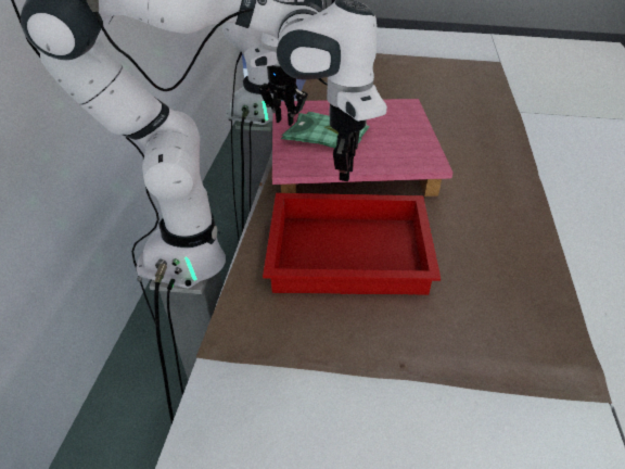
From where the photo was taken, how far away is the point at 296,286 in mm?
1078

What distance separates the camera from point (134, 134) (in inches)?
40.98

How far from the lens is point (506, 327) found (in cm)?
101.2

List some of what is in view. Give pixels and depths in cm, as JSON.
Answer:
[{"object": "tub", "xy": [364, 238], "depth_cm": 122.1}]

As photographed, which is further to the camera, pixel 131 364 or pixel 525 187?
pixel 131 364

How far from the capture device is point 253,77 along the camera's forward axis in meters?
1.770

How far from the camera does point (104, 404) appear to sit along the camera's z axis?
1.721m

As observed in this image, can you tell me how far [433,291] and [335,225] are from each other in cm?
31.4

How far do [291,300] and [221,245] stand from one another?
128.8 centimetres

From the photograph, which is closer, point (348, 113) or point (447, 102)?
point (348, 113)

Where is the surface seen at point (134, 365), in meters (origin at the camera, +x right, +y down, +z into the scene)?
(-0.656, 0.482, 1.835)

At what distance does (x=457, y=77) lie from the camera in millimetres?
1944

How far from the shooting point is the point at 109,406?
1.715 meters

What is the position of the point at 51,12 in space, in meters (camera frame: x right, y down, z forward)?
(-0.394, -0.336, 0.761)

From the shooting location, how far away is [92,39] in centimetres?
81.5

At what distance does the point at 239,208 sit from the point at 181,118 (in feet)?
4.729

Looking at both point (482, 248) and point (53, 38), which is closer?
point (53, 38)

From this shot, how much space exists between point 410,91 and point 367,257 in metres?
0.943
